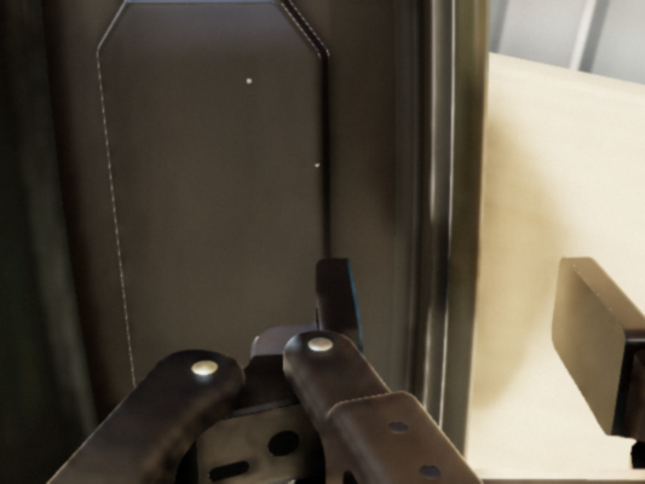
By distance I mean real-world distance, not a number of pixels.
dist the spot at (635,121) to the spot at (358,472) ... 12.2 cm.
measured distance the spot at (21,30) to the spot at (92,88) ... 2.5 cm.
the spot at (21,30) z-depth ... 21.1 cm.
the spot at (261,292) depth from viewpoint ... 21.8 cm.
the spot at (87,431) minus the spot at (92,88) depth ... 4.5 cm.
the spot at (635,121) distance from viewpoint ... 17.8 cm.
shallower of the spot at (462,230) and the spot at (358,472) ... The spot at (358,472).
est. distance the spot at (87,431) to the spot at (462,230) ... 16.5 cm.
